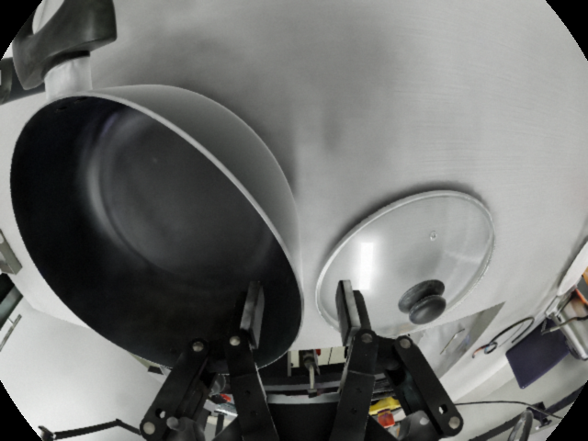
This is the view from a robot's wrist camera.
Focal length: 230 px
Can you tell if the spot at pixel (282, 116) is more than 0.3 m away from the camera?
no
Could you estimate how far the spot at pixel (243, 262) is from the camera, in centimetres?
23.4 cm
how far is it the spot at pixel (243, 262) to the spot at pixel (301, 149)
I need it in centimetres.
13.0 cm
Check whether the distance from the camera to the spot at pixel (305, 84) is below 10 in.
yes
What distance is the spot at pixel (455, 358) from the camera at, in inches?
19.0 in
